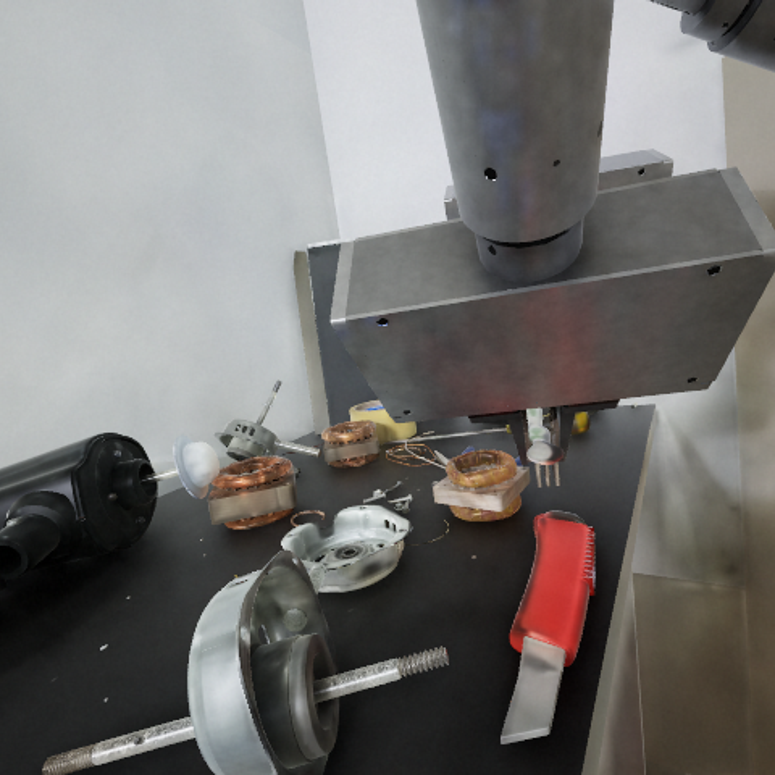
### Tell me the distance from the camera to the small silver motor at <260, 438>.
62.3 centimeters

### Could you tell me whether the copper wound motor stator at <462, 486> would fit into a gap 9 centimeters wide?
Yes

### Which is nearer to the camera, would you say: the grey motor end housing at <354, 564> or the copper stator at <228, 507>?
The grey motor end housing

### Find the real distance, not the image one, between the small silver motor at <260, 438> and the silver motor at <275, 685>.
47.2 centimeters

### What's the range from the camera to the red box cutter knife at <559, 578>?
27.6 centimeters

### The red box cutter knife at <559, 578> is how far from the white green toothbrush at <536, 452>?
7.9 centimeters

